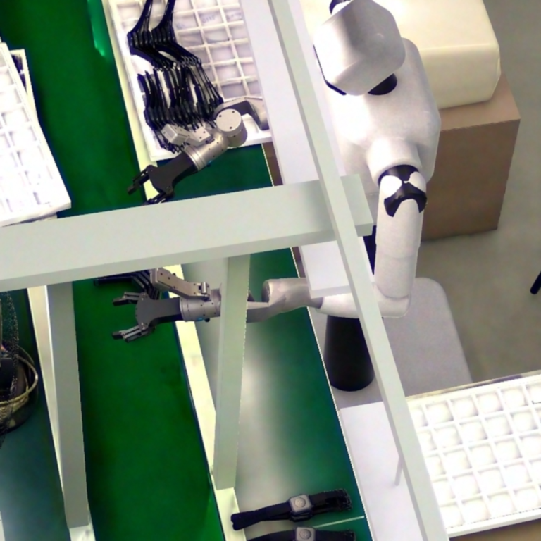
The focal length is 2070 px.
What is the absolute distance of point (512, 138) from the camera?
5242mm

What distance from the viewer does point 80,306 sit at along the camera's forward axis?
176.04 inches

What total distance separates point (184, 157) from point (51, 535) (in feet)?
2.917

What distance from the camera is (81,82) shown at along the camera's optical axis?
483.6cm

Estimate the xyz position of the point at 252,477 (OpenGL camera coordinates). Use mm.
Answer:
(-37, -423, -4242)

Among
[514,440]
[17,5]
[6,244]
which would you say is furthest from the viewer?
[17,5]

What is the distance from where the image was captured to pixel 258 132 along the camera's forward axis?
473.9 centimetres

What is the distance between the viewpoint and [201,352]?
14.467 ft

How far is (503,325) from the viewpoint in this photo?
5.387 meters

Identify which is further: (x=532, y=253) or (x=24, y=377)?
(x=532, y=253)

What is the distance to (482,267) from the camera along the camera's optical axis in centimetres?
549.3

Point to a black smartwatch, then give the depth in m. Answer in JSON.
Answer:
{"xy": [146, 94], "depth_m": 4.762}

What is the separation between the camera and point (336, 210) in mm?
3436

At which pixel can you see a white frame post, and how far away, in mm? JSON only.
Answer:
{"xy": [228, 322], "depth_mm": 3718}

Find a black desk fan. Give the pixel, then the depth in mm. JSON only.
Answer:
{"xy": [20, 402], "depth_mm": 4278}

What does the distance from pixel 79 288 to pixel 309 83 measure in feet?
3.572

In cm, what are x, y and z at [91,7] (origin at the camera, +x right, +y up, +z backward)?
(-43.0, 63.2, -497.2)

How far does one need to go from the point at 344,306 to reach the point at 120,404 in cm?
52.7

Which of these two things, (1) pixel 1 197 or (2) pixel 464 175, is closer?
(1) pixel 1 197

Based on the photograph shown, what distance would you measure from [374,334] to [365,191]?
929mm
